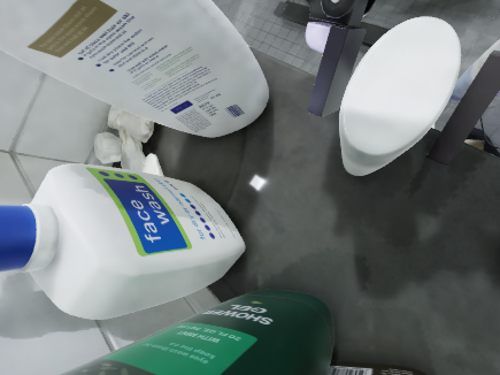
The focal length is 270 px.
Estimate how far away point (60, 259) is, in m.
0.133
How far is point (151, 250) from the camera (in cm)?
14.8
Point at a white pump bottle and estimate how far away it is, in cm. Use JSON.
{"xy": [139, 239], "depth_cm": 14.7}
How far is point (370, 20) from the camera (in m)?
1.104
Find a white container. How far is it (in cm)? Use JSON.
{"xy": [382, 109], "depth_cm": 9.1}
